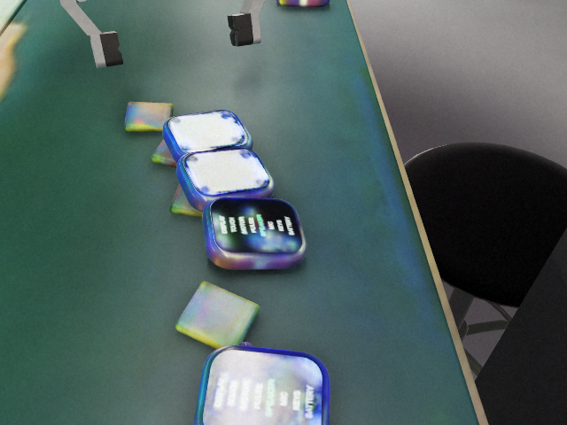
How far apart, point to point, are point (454, 180) and point (181, 322), in centimeters? Number only.
57.9

What's the depth to point (89, 164), in centimeters? Number only.
31.9

Estimate the distance between the camera and point (155, 354). Answer in centimeters. Number only.
22.9

What is the distance between the camera and point (454, 180), in centimeters? Number only.
73.5

What's the depth to point (146, 320), in centimeters? Number only.
24.1

Which is further into the scene, point (342, 76) or point (181, 322)?
point (342, 76)

From where this photo was taken, how far away is point (557, 347), in centimeters? Number only.
34.0

